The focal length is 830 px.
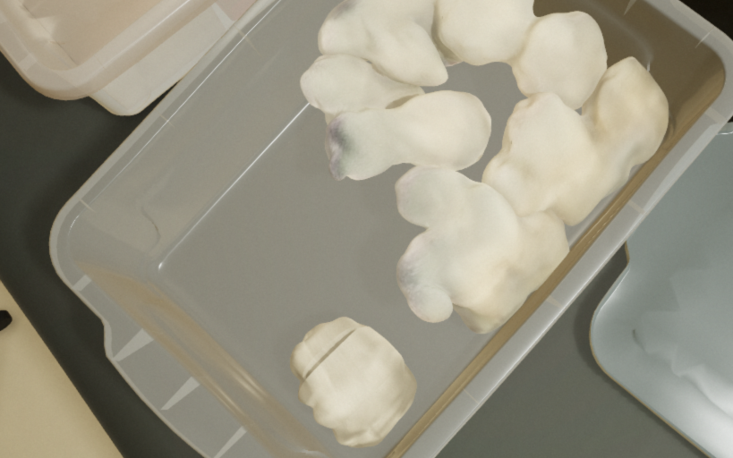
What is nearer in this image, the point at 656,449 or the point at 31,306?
the point at 656,449

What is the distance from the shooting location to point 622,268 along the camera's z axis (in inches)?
23.37

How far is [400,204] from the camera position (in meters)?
0.56

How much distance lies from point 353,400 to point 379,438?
34 millimetres

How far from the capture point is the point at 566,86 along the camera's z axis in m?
0.55

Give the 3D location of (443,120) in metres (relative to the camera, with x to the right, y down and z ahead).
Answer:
(0.051, -0.072, 0.542)

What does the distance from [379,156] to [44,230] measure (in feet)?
0.91

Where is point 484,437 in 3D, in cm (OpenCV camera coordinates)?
(8.4, 14.8, 58.1)

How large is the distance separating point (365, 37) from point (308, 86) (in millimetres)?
53

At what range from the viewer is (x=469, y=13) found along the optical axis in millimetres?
560

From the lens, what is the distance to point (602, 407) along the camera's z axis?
22.68 inches

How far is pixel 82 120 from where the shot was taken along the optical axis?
2.176 ft

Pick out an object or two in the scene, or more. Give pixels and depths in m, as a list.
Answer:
- loose white cotton (436,31): 0.593 m

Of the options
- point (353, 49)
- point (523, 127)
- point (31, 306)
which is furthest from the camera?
point (31, 306)

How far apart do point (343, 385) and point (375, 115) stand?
182mm

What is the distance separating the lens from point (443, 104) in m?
0.55

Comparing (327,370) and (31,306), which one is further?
(31,306)

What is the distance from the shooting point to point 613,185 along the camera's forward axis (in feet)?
1.82
